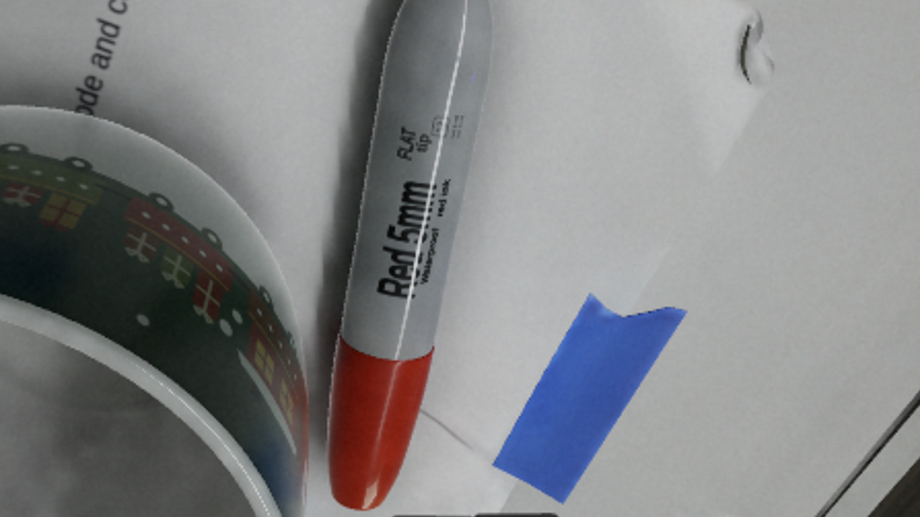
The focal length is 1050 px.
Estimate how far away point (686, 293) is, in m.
0.251
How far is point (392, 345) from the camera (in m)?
0.236
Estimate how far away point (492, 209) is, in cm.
24.0
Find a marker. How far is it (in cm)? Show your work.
Position in the image: (435, 101)
Endpoints: (368, 154), (468, 173)
Span in pixels = √((468 − 368)² + (173 − 154)²) = 102 px
Physical span ≈ 2.1 cm
Distance = focal length × physical span / span in pixels = 1050 × 2.1 / 102 = 21.6 cm
